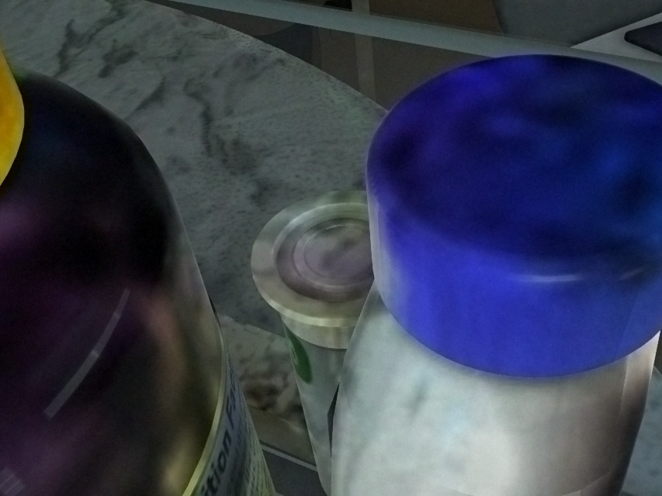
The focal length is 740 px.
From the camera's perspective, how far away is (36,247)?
69 mm

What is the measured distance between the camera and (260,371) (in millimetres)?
208

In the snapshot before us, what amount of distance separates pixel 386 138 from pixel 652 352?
0.041 metres

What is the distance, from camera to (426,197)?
76 mm

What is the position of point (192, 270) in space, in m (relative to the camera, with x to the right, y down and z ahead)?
(-0.017, 0.003, 0.090)

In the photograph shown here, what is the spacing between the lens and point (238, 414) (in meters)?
0.107

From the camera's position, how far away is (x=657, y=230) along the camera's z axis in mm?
70

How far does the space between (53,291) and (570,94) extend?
0.060 meters

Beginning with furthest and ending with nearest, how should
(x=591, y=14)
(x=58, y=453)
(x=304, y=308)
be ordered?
(x=591, y=14) → (x=304, y=308) → (x=58, y=453)

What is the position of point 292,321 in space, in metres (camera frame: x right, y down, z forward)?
(-0.007, 0.014, 0.141)

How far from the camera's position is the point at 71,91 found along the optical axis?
0.093 metres

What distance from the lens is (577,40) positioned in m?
0.855

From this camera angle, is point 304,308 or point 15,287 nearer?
point 15,287

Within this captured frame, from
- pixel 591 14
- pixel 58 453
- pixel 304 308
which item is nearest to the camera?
pixel 58 453

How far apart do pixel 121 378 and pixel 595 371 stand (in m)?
0.051

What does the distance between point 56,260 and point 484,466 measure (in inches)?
1.99

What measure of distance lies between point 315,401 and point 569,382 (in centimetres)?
8.5

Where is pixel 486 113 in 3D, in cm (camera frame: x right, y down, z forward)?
(1.8, -1.5, 8.5)

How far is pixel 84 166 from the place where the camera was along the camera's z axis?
79mm

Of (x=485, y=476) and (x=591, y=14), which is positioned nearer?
(x=485, y=476)

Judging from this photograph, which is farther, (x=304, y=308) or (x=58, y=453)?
(x=304, y=308)

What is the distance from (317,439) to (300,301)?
5.5 cm

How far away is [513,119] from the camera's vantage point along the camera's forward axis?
0.084 meters
